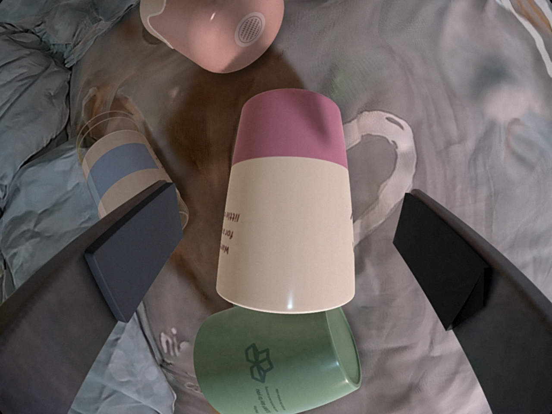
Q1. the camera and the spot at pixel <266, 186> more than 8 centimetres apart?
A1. yes

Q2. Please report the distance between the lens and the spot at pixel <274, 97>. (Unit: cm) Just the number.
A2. 11.1

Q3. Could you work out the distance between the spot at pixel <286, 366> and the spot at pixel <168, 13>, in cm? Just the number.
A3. 22.4

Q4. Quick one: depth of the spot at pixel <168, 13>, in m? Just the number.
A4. 0.107

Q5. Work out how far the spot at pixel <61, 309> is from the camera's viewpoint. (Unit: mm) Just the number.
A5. 28

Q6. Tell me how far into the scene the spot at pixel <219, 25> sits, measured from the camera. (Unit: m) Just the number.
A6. 0.108

